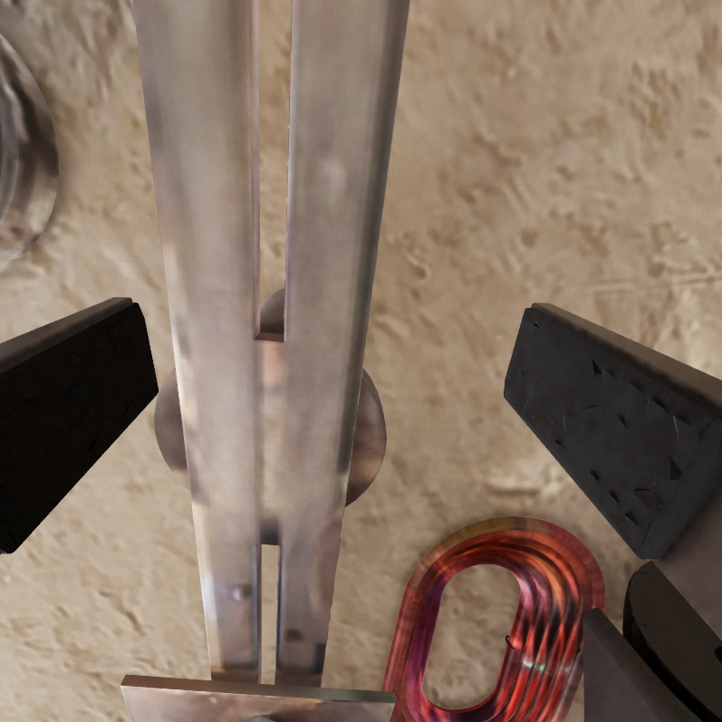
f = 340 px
1. What distance separates the point at (600, 605) from the camera?
Roughly 0.366 metres from the viewpoint.
2. The point at (526, 548) is how far from the camera?
The camera is 0.341 metres from the point at (526, 548).
3. Tell me the distance between the point at (94, 438) and the point at (387, 703).
My estimate is 0.259 metres.
4. does the point at (94, 438) sit further than 0.088 metres away from the lens
Nope
5. Taking depth into account, what's the distance between the point at (364, 61) and the point at (526, 548)?
Close to 0.391 metres.
